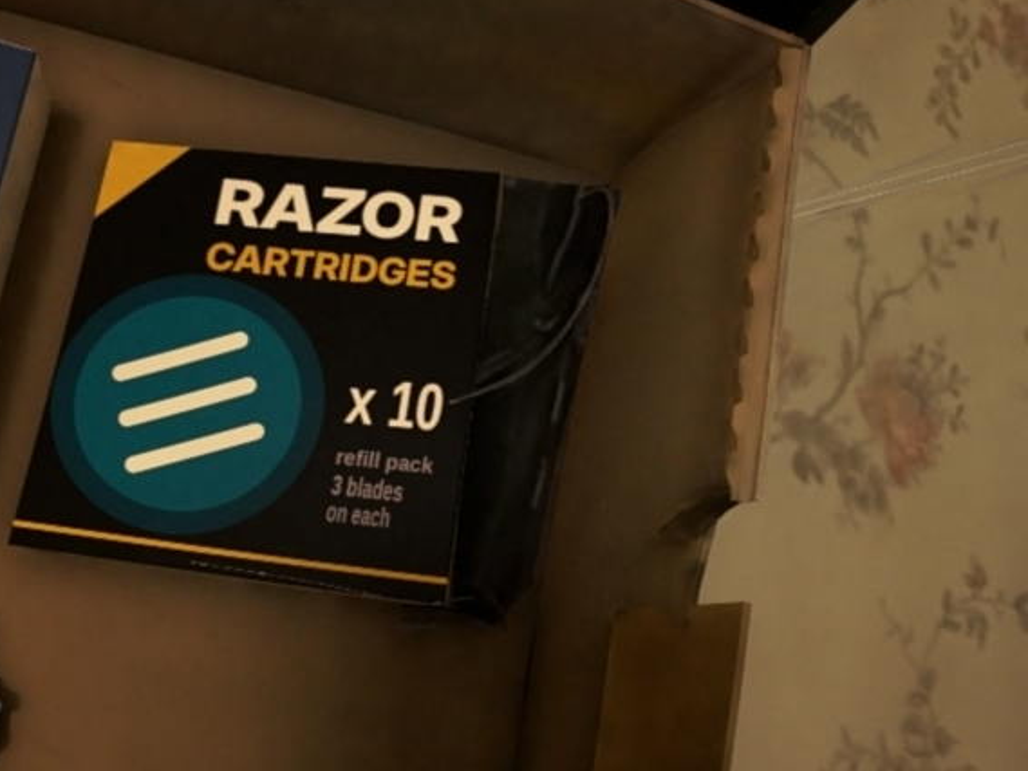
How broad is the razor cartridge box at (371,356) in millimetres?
111
